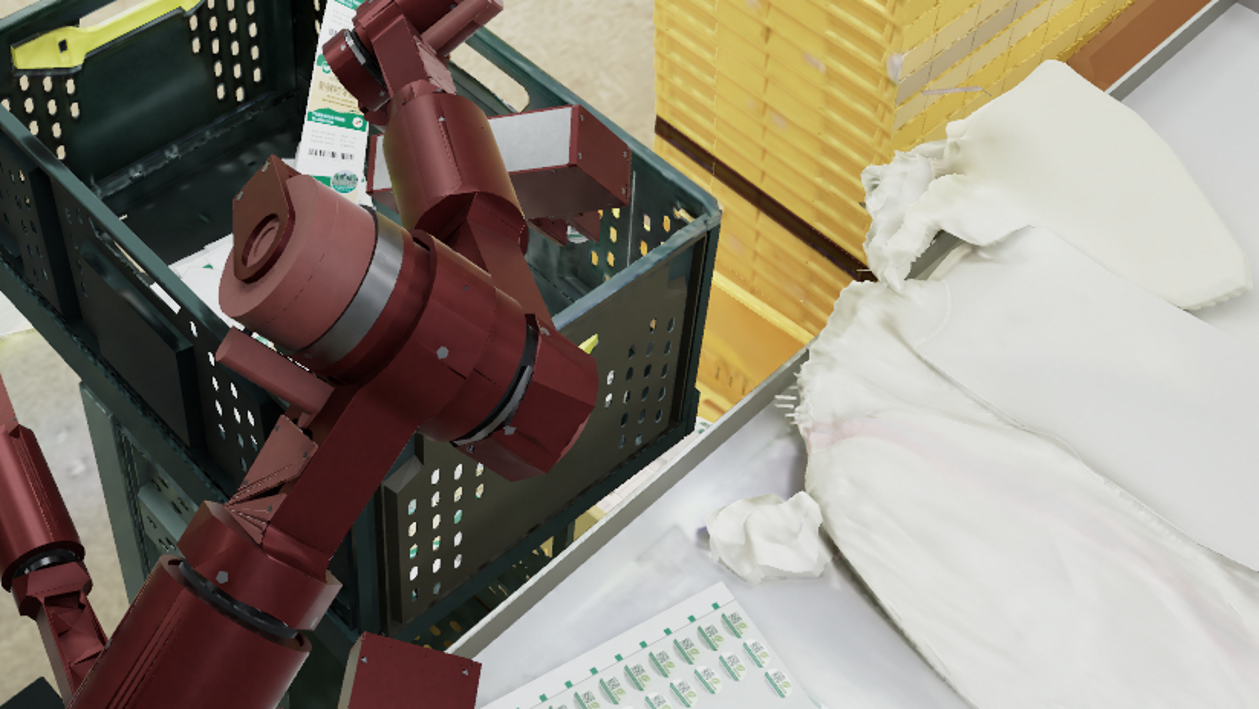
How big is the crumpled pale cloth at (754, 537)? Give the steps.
Actual size ≈ 9.0 cm
Edges: (709, 541), (827, 532)
Apparent size = √((827 − 709)² + (541 − 532)²) = 118 px
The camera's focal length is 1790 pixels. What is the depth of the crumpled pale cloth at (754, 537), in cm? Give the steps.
Distance = focal length × actual size ÷ apparent size = 1790 × 9.0 ÷ 118 = 136.5 cm
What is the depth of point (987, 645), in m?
1.285
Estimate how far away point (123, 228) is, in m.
1.419
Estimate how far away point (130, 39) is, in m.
1.724
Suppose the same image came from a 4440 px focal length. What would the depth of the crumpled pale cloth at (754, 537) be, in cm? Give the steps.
Distance = focal length × actual size ÷ apparent size = 4440 × 9.0 ÷ 118 = 338.6 cm
